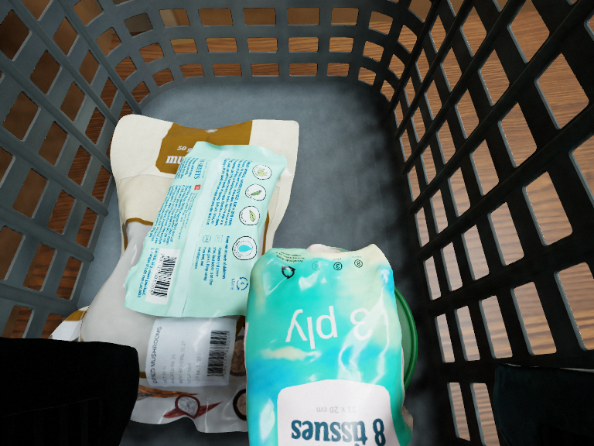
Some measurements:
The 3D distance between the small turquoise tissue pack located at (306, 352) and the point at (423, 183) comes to 15.6 centimetres.
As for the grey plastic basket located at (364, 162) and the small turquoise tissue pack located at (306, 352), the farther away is the grey plastic basket.
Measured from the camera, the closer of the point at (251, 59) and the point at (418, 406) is the point at (418, 406).
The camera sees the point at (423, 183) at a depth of 21.4 centimetres.
